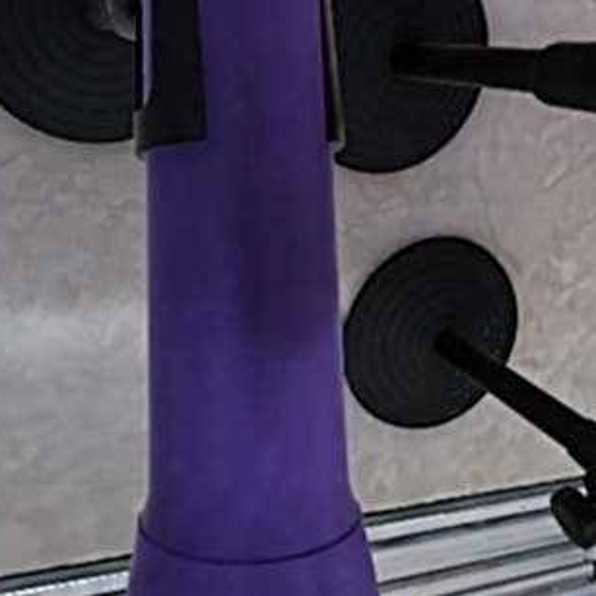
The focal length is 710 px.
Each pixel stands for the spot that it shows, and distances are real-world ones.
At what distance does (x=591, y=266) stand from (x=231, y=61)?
40.7 cm

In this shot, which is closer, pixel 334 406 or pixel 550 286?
pixel 334 406

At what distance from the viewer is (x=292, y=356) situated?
0.367ft

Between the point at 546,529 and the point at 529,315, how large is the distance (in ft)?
0.539

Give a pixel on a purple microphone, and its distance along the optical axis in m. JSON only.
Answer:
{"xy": [251, 530], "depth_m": 0.112}

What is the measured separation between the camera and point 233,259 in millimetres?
108

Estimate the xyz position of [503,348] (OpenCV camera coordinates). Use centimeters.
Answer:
(12.1, 2.7, 43.7)

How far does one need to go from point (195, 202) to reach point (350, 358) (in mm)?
299

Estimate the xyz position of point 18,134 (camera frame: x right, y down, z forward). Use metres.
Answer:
(-0.120, -0.070, 0.291)

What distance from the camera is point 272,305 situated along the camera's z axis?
0.110 m

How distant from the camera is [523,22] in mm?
378

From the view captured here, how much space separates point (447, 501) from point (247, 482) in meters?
0.406

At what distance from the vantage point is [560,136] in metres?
0.416

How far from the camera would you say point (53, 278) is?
12.59 inches

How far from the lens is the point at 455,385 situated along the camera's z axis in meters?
0.427

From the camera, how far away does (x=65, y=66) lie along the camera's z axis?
0.278 metres

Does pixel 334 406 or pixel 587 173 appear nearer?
pixel 334 406
